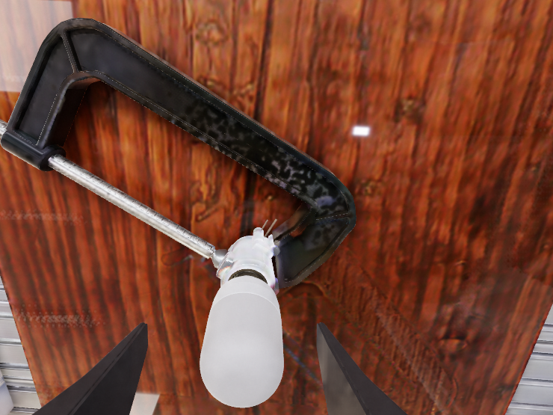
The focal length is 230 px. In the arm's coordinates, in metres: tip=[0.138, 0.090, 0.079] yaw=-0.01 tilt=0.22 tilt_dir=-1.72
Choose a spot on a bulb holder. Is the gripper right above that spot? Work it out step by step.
Bulb holder: at (241, 256)
Going straight down, the gripper lands at: (246, 219)
Gap right in the picture ≈ -0.003 m
Gap up in the picture ≈ -0.013 m
Picture right, in the arm's axes = (cos(yaw), sin(yaw)) = (cos(-0.01), sin(-0.01)) = (1.000, -0.010)
Picture up, in the arm's axes = (-sin(yaw), cos(yaw)) = (0.010, 1.000)
Move = gap right * picture right + gap up * picture up = -0.003 * (1.000, -0.010) + (-0.013) * (0.010, 1.000) = (-0.003, -0.013) m
Target = tip + move = (0.138, 0.090) + (-0.003, -0.013) = (0.135, 0.077) m
Distance to move = sqrt((-0.003)^2 + (-0.013)^2) = 0.013 m
Lined up (within 0.02 m)? 0.013 < 0.02, so yes
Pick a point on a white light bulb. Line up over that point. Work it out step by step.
White light bulb: at (247, 301)
Going straight down, the gripper lands at: (246, 219)
Gap right in the picture ≈ 0.005 m
Gap up in the picture ≈ -0.011 m
Picture right, in the arm's axes = (cos(yaw), sin(yaw)) = (cos(-0.01), sin(-0.01)) = (1.000, -0.010)
Picture up, in the arm's axes = (-sin(yaw), cos(yaw)) = (0.010, 1.000)
Move = gap right * picture right + gap up * picture up = 0.005 * (1.000, -0.010) + (-0.011) * (0.010, 1.000) = (0.005, -0.011) m
Target = tip + move = (0.138, 0.090) + (0.005, -0.011) = (0.143, 0.079) m
Distance to move = sqrt(0.005^2 + (-0.011)^2) = 0.012 m
Lined up before the move (within 0.02 m)? 0.012 < 0.02, so yes
